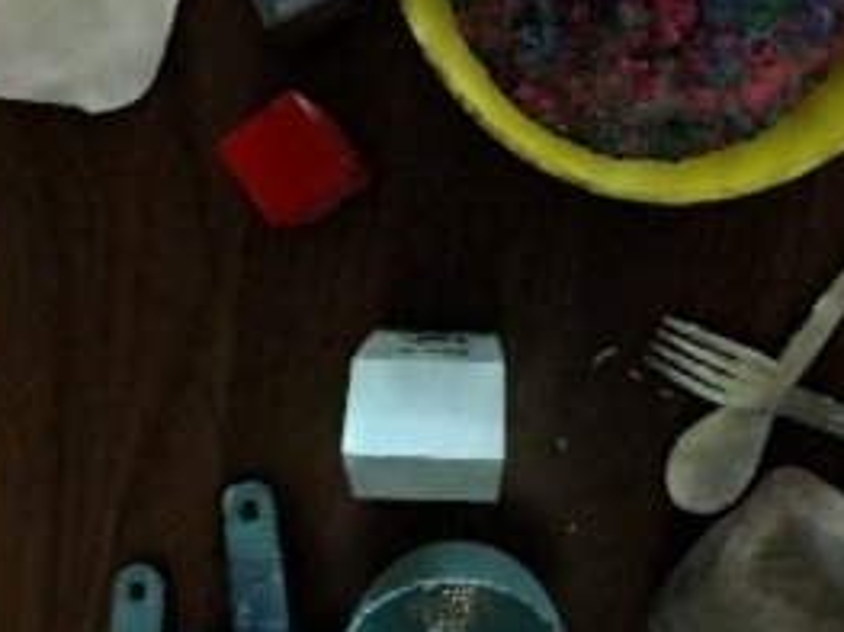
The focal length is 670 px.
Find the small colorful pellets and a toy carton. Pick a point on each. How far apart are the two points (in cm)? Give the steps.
Small colorful pellets: at (781, 40), depth ≈ 21.8 cm
Toy carton: at (425, 399), depth ≈ 21.7 cm
Gap in the image plane ≈ 16.4 cm
Depth gap = 21.8 - 21.7 = 0.1 cm
Distance = sqrt(gap in the image plane^2 + depth gap^2) = sqrt(16.4^2 + 0.1^2) = 16.4 cm
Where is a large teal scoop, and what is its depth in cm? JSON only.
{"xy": [486, 627], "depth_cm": 30.5}
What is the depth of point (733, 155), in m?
0.219
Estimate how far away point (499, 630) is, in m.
0.304
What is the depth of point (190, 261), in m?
0.270
